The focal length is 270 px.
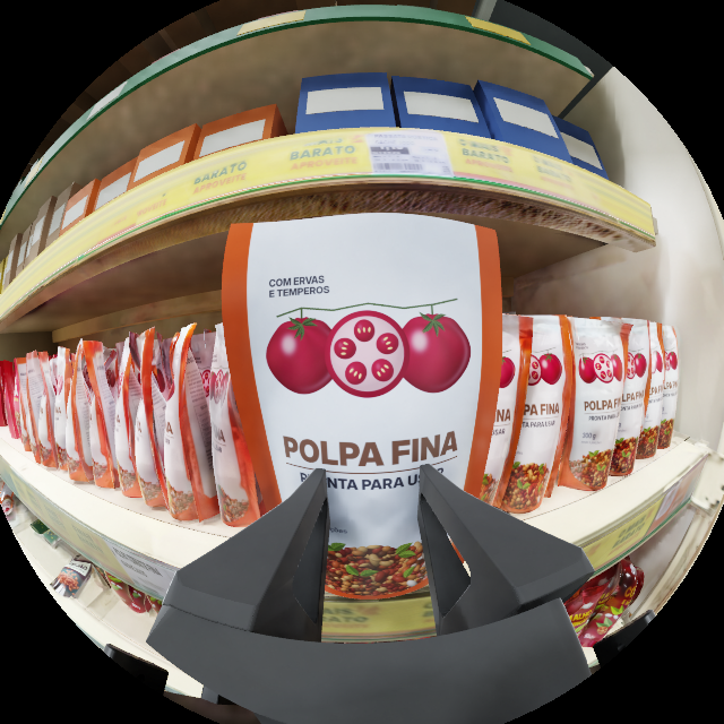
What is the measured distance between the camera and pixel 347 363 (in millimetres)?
94

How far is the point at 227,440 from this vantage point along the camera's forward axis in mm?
177

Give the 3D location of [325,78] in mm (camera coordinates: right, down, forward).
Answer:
(-52, -402, 223)

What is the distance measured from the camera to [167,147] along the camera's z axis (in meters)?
0.24

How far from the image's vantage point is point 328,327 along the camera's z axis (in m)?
0.10

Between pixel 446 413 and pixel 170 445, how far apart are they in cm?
20.7

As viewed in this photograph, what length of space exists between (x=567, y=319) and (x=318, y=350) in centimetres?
24.6

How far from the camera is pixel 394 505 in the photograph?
91 millimetres

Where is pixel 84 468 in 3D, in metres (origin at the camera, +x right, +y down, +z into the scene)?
(-0.346, 0.133, 0.184)

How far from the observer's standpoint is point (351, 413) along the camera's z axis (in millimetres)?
92

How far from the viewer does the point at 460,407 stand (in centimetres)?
9.8

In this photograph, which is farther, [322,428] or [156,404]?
[156,404]

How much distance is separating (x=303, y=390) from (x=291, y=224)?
66 mm

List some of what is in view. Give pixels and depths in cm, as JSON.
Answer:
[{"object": "standing white sachet", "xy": [190, 493], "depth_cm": 17.9}]

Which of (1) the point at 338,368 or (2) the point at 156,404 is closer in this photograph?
(1) the point at 338,368

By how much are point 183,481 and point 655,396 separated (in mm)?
515

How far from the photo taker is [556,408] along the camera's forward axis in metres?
0.19

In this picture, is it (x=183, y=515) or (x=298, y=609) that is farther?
(x=183, y=515)
